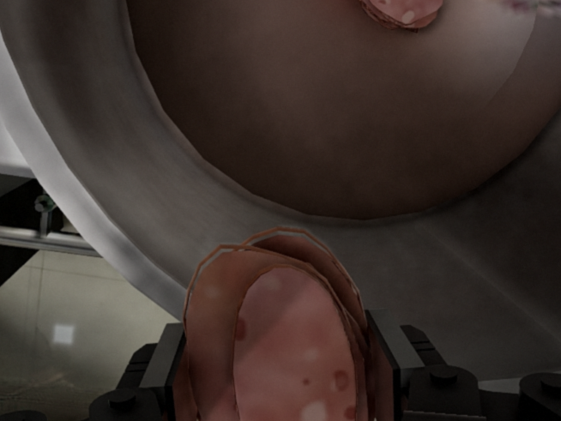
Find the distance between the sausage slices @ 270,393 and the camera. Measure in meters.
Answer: 0.133 m.
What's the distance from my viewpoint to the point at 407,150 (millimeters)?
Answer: 436 mm.
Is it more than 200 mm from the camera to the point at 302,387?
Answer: No.
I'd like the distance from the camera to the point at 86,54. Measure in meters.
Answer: 0.294 m.
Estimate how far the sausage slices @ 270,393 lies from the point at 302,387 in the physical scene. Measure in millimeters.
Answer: 7 mm.
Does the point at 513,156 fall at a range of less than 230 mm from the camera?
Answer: No.
